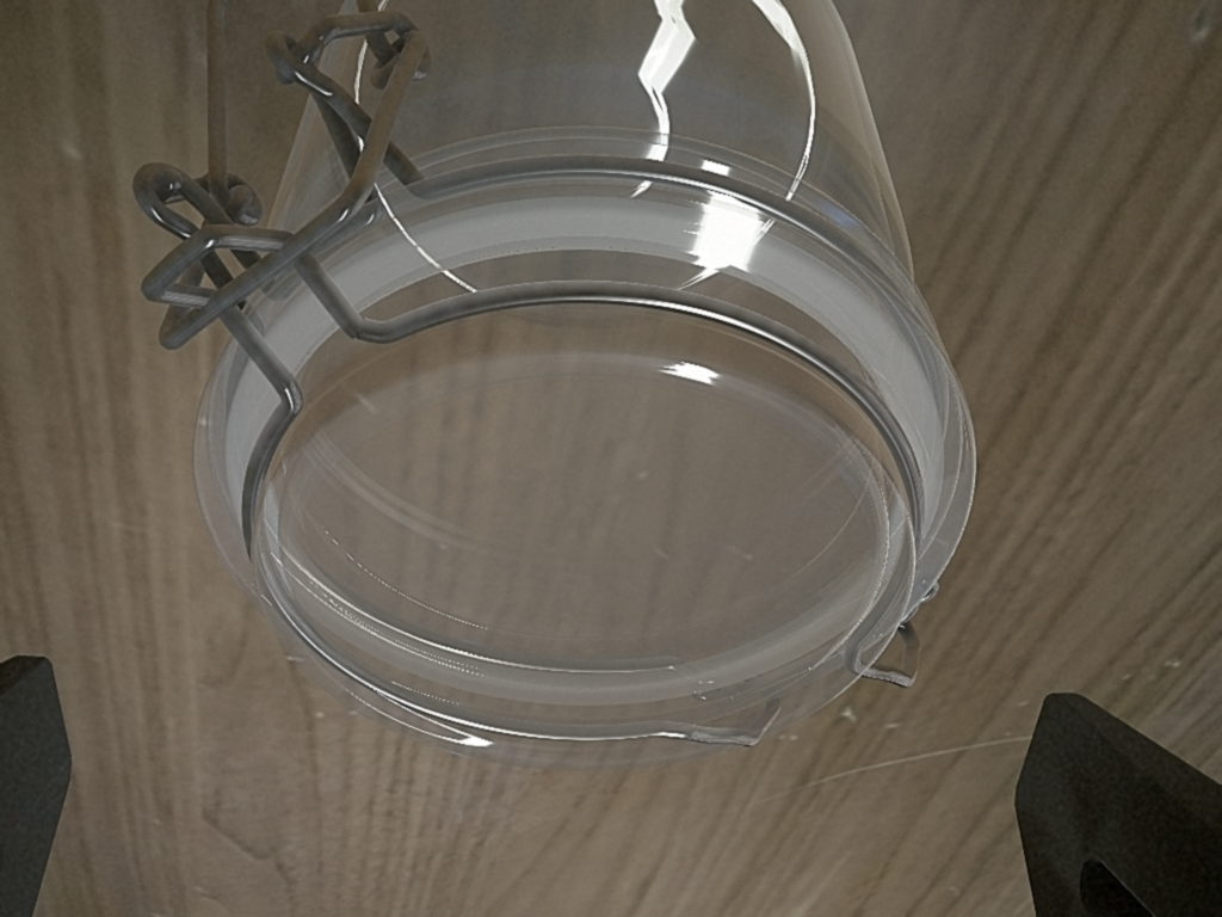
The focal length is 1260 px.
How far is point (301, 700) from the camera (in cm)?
29.6
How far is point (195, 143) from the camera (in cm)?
19.1
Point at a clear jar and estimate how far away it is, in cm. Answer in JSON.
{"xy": [703, 436], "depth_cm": 11.1}
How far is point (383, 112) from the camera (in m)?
0.11
